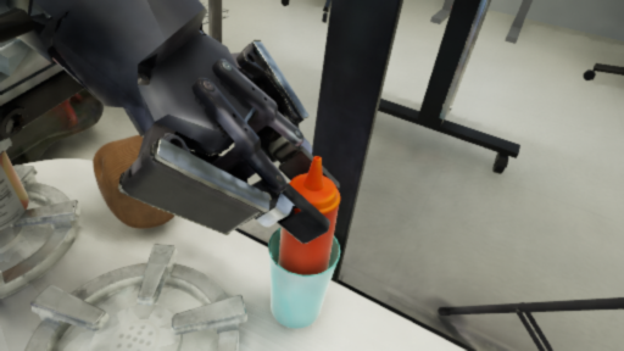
**Question:** Let me know the depth of the spot at 228,94. [cm] Number only.
**Answer:** 21.3

**Question:** What depth does the camera see the spot at 198,105 at? [cm] Number only.
**Answer:** 19.0

**Question:** Depth estimate for the turquoise cup seen at 296,290, please. [cm] Number only.
**Answer:** 25.5

**Question:** Figure out whether the spot at 7,59 or the spot at 411,112 is nearer the camera.
**Answer:** spot at 7,59

**Question:** How far is the spot at 149,139 from where the picture was taken? [cm] Number only.
**Answer:** 16.8

